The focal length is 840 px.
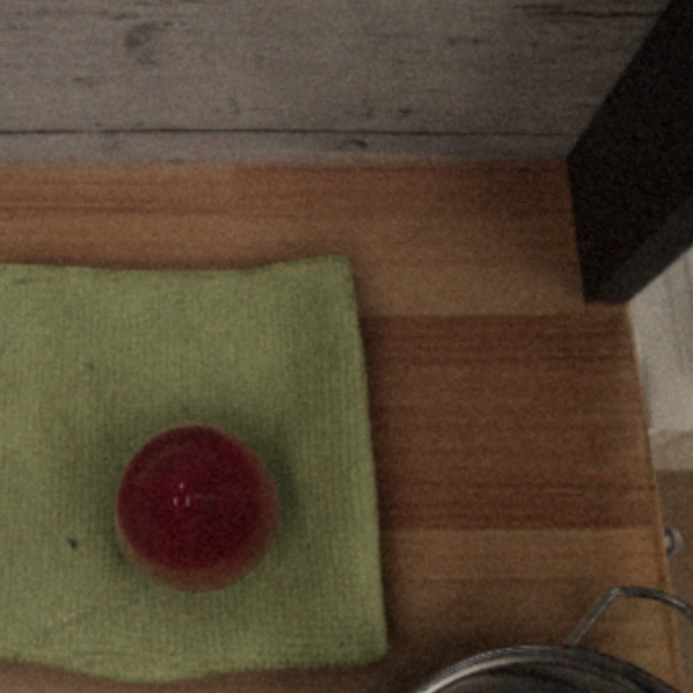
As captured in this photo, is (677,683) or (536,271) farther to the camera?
(536,271)

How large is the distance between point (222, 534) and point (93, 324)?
79 mm

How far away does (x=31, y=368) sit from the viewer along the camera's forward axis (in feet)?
0.721

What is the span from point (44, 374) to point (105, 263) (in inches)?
1.56

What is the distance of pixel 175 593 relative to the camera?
20.5 cm

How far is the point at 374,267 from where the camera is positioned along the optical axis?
0.819 feet

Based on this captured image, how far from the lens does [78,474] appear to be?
8.34 inches

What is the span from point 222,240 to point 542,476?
0.112 meters

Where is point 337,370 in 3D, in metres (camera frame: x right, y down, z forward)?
(-0.003, 0.006, 0.224)

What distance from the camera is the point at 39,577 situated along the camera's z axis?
0.661 ft

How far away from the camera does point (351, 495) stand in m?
0.214

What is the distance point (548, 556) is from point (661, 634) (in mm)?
34

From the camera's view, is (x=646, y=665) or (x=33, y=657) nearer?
(x=33, y=657)

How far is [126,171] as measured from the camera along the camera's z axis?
0.251 m

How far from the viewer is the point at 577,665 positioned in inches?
7.57

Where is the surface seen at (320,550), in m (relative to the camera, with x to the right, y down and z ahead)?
(-0.007, 0.051, 0.210)

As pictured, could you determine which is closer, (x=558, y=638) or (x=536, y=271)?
(x=558, y=638)
